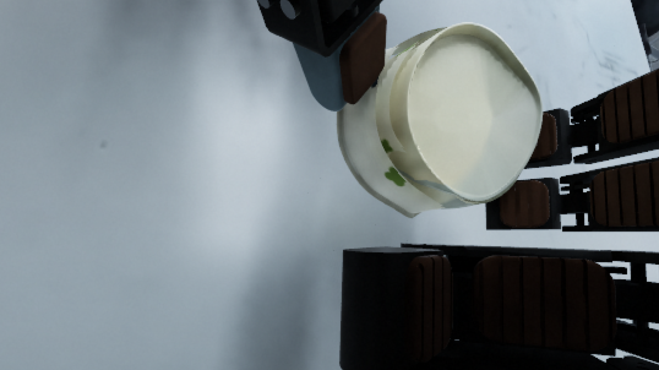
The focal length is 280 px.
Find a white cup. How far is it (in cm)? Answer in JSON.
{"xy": [451, 113], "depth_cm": 9.2}
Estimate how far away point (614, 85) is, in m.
0.32
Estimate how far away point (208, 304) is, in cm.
14.5
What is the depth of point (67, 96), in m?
0.15
